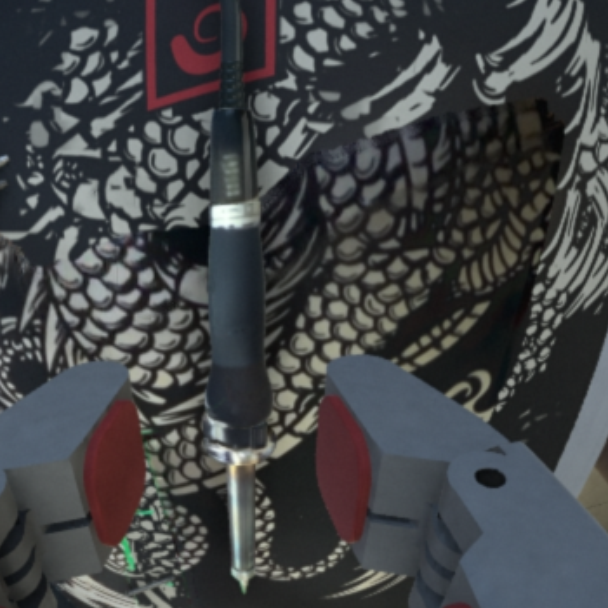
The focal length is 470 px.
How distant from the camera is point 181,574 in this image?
210 mm

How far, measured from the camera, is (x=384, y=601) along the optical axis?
243 millimetres

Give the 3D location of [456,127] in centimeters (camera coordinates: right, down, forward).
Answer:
(5.1, -5.6, 13.9)

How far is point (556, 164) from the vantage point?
148 mm

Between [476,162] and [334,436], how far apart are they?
0.101m

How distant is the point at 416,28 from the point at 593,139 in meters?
0.080

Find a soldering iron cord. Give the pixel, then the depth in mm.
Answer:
[228, 13], 111 mm

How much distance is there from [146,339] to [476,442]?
11.3 centimetres

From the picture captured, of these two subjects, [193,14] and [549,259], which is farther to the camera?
[549,259]

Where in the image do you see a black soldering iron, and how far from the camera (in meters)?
(231,327), 0.136 meters

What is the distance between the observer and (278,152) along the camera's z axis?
0.446 ft

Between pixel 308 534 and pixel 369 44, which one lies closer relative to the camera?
pixel 369 44

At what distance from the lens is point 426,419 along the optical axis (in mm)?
95

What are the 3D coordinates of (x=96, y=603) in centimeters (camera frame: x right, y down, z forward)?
(-11.7, 18.2, 21.9)

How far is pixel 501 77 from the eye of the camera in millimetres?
134

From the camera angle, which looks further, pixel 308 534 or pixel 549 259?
pixel 308 534

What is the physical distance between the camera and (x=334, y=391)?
0.365ft

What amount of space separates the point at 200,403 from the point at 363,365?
75mm

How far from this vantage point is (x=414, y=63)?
0.426 feet
